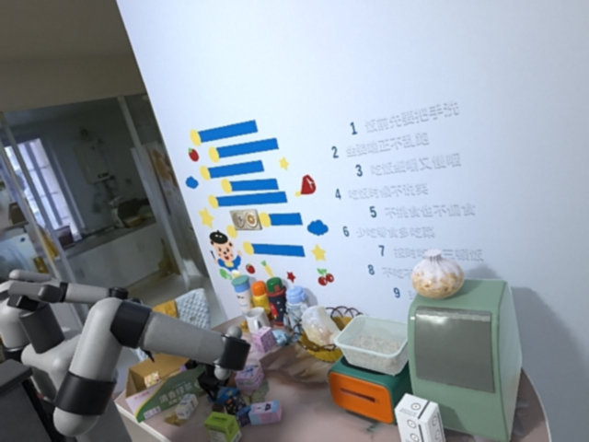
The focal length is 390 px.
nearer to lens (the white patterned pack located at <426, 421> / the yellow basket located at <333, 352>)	The white patterned pack.
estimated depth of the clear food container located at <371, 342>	0.995 meters.
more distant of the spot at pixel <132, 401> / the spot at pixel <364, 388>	The spot at pixel <132, 401>.
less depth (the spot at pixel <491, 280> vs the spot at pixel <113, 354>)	The spot at pixel <113, 354>.
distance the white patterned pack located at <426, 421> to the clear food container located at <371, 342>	0.221 meters.
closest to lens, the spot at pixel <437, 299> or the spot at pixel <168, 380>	The spot at pixel <437, 299>.
